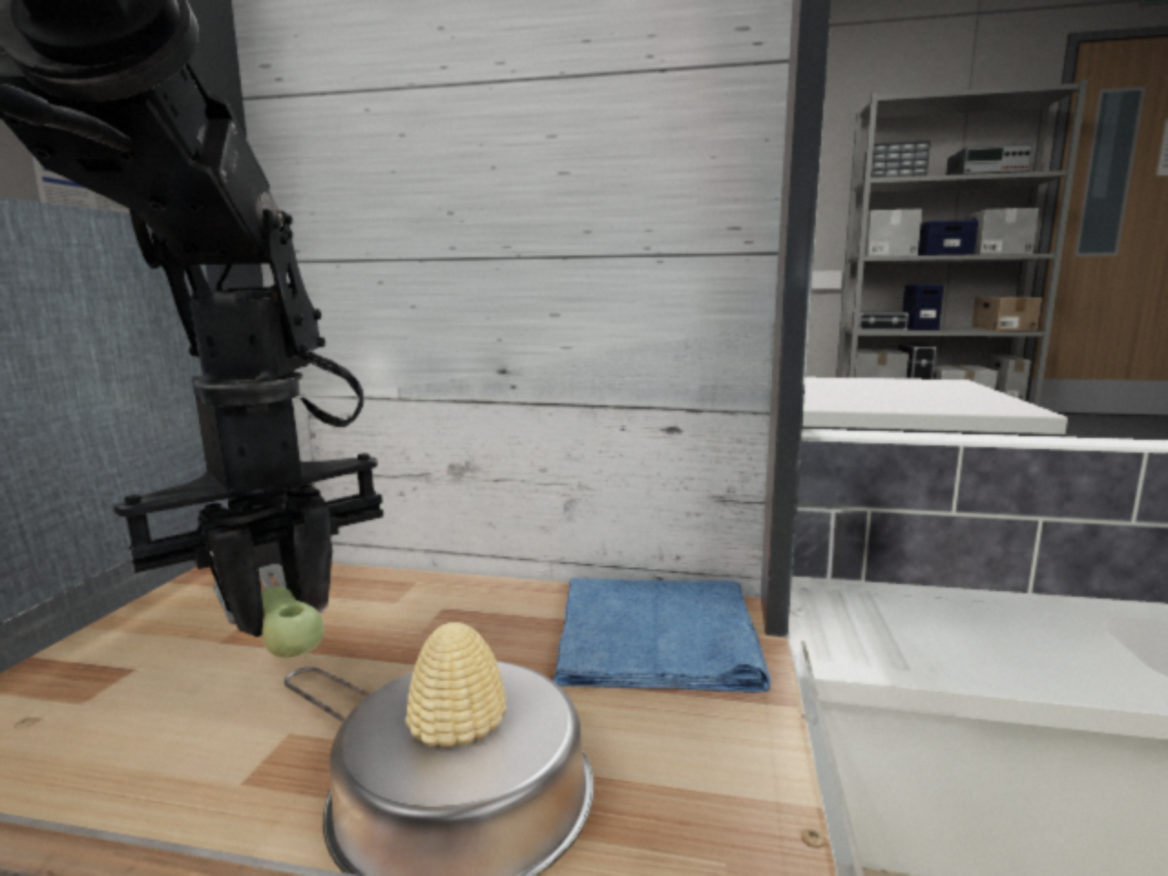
Please give distance of the blue cloth @ (603, 636) from the yellow corn @ (449, 672).
=> around 13.5cm
Find the true width of the yellow corn @ (449, 672).
=> around 3.4cm
Can you see whether the blue cloth @ (603, 636) or the yellow corn @ (449, 672) is farther from the camera?
=> the blue cloth
